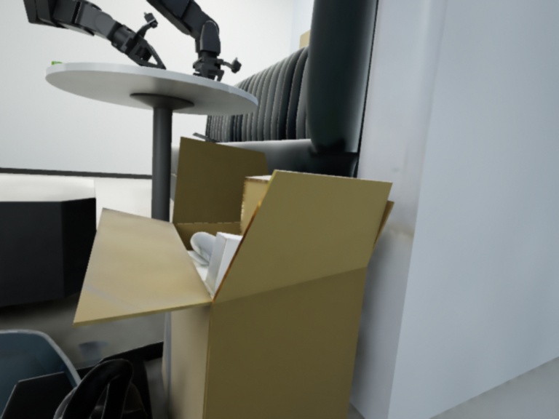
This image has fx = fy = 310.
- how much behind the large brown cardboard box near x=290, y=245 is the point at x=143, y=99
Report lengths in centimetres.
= 47.0
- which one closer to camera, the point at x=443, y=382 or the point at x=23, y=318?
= point at x=443, y=382
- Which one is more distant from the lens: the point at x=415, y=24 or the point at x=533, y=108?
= point at x=533, y=108
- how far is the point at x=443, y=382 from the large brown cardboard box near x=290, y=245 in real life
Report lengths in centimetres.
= 40.1
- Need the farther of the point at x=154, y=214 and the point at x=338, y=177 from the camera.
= point at x=154, y=214
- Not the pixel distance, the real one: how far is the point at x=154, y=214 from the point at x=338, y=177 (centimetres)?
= 67.2
